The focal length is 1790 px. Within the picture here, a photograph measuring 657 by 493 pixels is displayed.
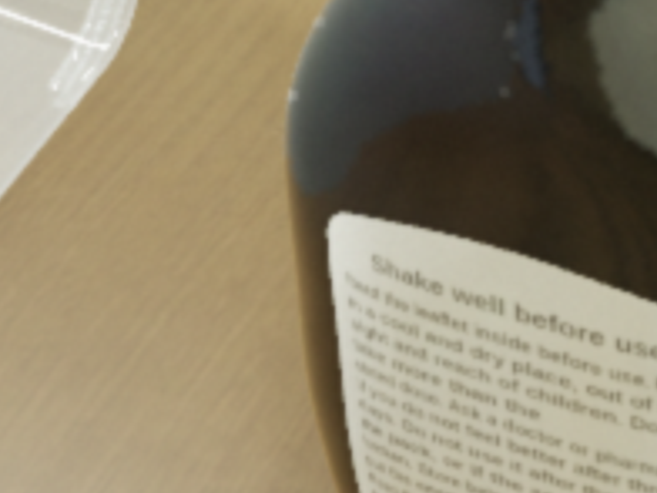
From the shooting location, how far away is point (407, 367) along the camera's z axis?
0.155 meters

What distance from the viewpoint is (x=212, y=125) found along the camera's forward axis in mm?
245

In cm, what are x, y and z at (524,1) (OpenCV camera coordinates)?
(1.4, -1.7, 12.4)

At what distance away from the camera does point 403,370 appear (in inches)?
6.14

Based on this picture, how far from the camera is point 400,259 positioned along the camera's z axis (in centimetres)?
14.6

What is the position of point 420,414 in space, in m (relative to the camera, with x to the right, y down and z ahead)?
(0.008, 0.015, 0.159)

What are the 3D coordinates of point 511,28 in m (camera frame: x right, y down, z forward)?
(0.013, -0.015, 0.125)

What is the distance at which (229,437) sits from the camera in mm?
205

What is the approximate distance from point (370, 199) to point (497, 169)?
14mm

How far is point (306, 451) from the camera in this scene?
203 mm

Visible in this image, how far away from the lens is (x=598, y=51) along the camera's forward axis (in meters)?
0.124

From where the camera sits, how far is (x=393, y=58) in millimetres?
133

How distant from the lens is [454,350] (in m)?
0.150
